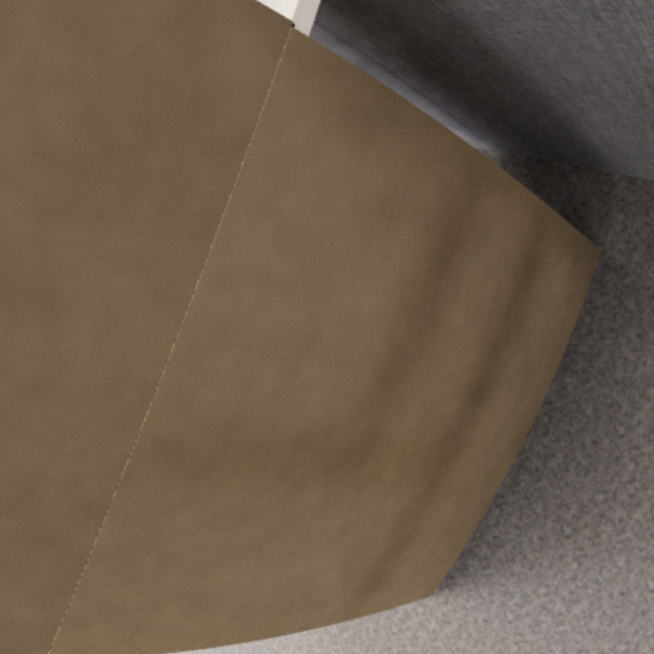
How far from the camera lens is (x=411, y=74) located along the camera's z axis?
0.711m

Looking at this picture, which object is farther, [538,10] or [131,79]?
[538,10]

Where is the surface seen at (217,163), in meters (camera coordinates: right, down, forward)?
(-0.072, -0.109, 0.356)

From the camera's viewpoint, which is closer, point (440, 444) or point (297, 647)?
point (440, 444)

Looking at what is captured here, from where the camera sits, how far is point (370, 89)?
1.360 ft

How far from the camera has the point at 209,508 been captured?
476 millimetres

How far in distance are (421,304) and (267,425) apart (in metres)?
0.189

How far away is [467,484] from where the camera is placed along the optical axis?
771 mm

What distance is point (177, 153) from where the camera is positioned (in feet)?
1.100

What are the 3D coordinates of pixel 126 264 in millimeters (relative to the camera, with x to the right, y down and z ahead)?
(-129, -39, 342)

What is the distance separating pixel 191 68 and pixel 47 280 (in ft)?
0.540

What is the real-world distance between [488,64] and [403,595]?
74.1 centimetres

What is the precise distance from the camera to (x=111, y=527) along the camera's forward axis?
1.375 feet

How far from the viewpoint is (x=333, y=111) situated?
0.400 m

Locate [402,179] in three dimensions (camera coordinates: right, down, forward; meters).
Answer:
(0.068, -0.124, 0.469)

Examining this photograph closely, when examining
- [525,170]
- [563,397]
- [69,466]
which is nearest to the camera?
[69,466]

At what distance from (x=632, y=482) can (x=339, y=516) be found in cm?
43.1

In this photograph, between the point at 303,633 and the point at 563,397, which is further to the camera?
the point at 303,633

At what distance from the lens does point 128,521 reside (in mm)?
427

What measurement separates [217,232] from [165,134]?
0.079 m

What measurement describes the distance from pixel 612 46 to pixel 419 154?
0.214 m

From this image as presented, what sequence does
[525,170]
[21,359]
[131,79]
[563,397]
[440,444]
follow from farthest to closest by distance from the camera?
1. [525,170]
2. [563,397]
3. [440,444]
4. [21,359]
5. [131,79]

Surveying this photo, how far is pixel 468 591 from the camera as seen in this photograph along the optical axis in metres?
0.843
